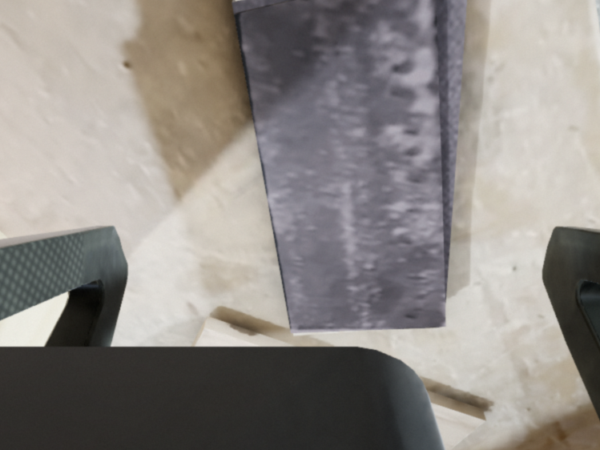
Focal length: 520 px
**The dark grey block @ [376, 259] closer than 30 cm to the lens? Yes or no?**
Yes.

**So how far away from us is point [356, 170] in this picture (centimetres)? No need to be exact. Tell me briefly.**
Roughly 18 cm from the viewpoint.

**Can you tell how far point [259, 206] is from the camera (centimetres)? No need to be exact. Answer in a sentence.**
The camera is 20 cm from point [259, 206].

